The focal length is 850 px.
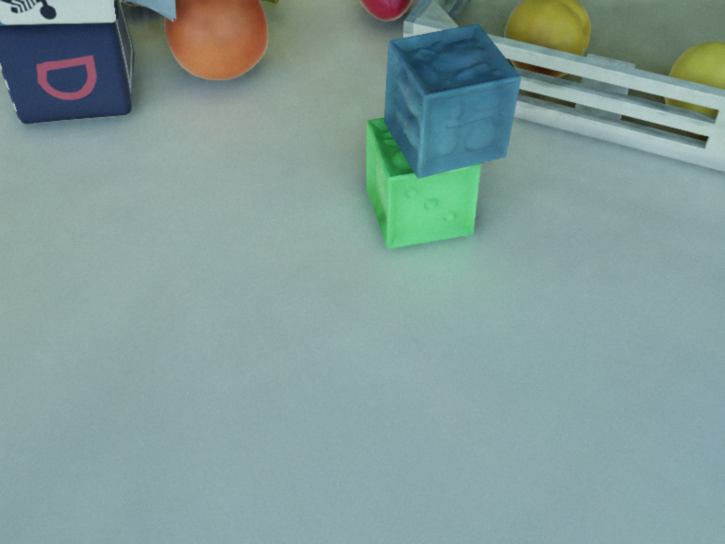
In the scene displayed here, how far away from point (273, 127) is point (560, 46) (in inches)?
8.01

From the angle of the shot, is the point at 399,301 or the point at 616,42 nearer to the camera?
the point at 399,301

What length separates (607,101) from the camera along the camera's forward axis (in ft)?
1.821

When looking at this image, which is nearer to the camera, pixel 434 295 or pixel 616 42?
pixel 434 295

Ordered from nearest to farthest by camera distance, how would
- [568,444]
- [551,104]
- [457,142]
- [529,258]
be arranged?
[568,444], [457,142], [529,258], [551,104]

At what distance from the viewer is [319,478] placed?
405mm

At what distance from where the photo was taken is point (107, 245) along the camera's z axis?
510 mm

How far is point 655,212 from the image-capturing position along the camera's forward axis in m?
0.530

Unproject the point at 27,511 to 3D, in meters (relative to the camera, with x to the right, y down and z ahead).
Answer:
(-0.155, 0.111, 0.393)

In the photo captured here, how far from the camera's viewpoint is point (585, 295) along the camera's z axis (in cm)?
48.3

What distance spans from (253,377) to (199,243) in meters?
0.107

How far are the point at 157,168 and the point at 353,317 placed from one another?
18.1 cm

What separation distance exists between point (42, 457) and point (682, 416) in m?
0.318

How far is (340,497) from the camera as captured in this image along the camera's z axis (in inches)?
15.68

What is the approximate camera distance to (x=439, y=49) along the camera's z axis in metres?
0.462

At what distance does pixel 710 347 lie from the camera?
458 mm

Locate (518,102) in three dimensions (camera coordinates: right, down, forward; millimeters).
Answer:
(107, -116, 584)
